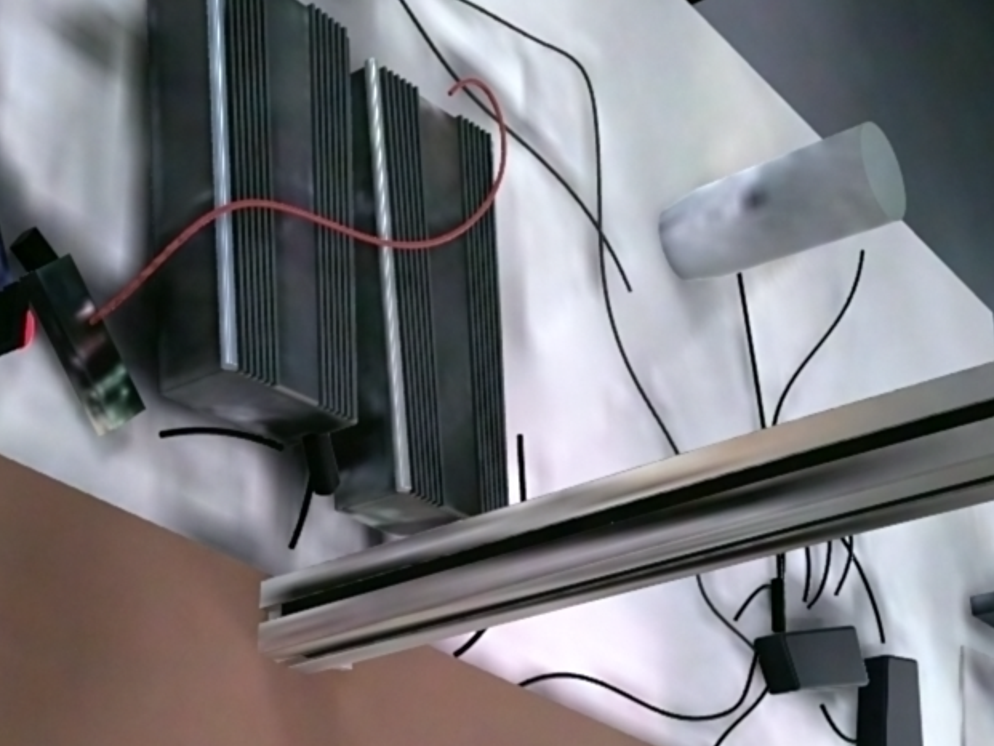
is the grey cylinder located at <698, 247> thinner than 0.03 m across

Nope.

